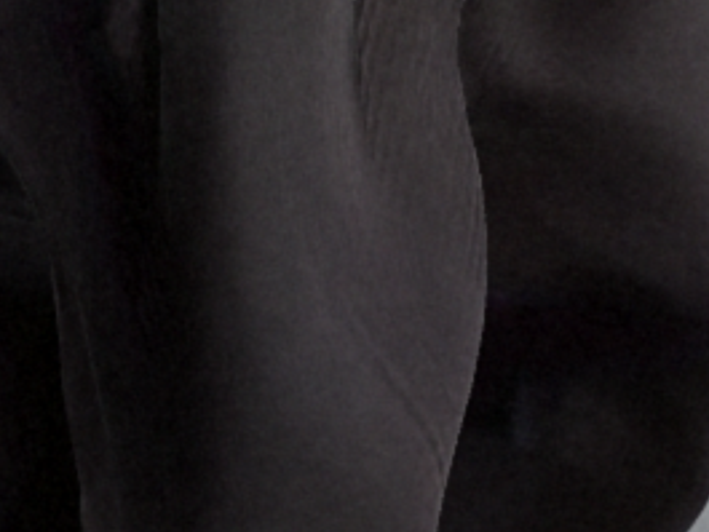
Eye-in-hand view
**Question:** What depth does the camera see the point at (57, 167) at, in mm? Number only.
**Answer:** 120

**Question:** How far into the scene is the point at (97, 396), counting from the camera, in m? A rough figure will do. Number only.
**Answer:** 0.12

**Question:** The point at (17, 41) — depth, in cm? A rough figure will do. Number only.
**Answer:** 12

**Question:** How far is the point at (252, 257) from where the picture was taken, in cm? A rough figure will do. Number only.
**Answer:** 10

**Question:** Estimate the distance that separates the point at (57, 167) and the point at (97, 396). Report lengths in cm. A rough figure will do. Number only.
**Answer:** 2

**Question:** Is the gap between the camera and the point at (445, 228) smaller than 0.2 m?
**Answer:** yes

